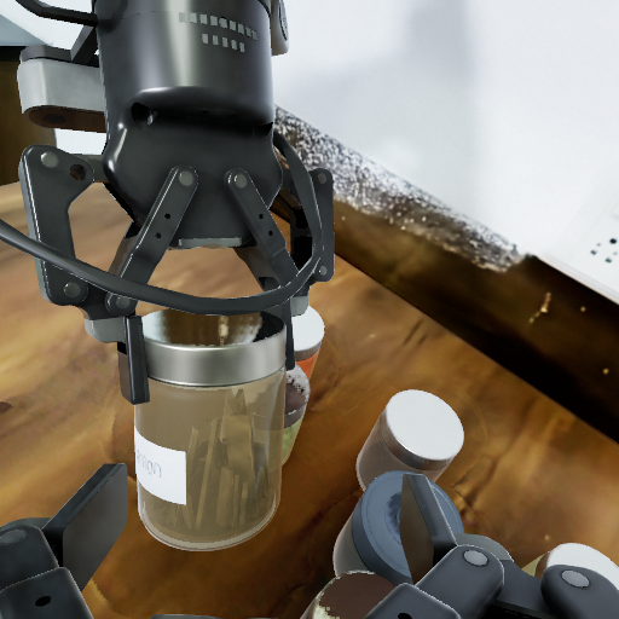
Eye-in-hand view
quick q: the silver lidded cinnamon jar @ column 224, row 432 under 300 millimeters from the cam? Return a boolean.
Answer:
true
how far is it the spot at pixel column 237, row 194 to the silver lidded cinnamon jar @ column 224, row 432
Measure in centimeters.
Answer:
10.5 centimeters
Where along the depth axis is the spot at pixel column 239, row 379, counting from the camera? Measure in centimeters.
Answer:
19.4 centimeters
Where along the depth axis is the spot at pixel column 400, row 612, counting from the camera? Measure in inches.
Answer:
3.1 inches
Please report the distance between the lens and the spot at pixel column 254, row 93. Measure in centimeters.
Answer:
19.0 centimeters
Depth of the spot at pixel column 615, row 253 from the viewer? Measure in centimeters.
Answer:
51.3 centimeters
